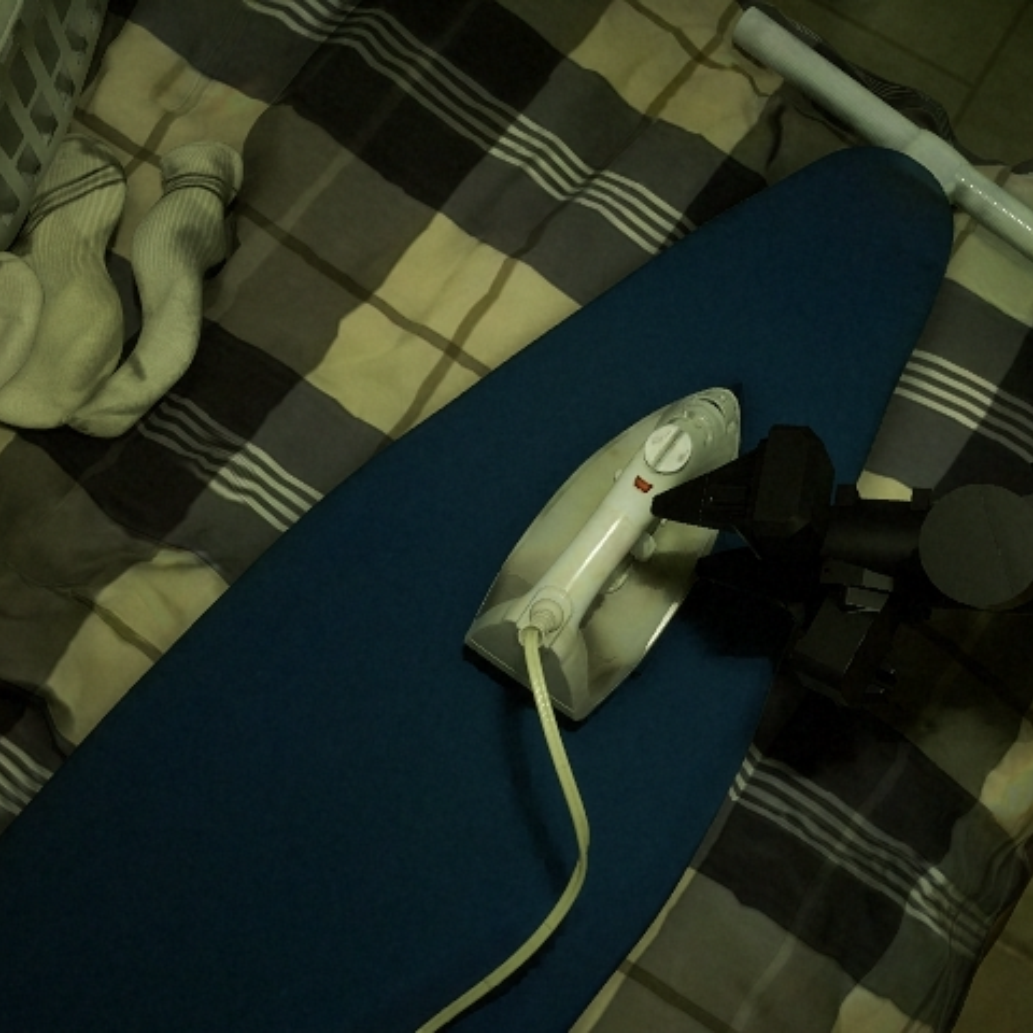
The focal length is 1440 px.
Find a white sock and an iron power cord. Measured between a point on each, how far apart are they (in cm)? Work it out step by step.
White sock: at (171, 330), depth ≈ 99.5 cm
Iron power cord: at (543, 610), depth ≈ 81.0 cm
Offset across the image ≈ 32.6 cm
Depth offset = 99.5 - 81.0 = 18.5 cm
Distance = √(offset across the image² + depth offset²) = √(32.6² + 18.5²) = 37.5 cm
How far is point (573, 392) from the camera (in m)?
0.982
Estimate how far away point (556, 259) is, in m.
1.013
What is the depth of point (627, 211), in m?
1.026
